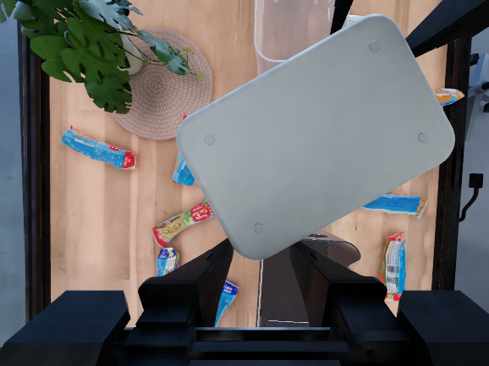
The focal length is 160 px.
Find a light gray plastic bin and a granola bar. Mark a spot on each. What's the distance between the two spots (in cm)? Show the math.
Light gray plastic bin: at (346, 106), depth ≈ 11.2 cm
Granola bar: at (182, 220), depth ≈ 27.4 cm
Difference in the image plane ≈ 22.7 cm
Depth difference = 27.4 - 11.2 = 16.2 cm
Total distance = sqrt(difference in the image plane^2 + depth difference^2) = sqrt(22.7^2 + 16.2^2) = 27.9 cm
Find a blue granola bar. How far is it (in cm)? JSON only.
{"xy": [114, 157], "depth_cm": 27.2}
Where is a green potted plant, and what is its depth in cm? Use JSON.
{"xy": [112, 55], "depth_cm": 19.2}
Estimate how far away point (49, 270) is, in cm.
29.4
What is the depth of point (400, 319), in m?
0.06
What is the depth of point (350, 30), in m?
0.11
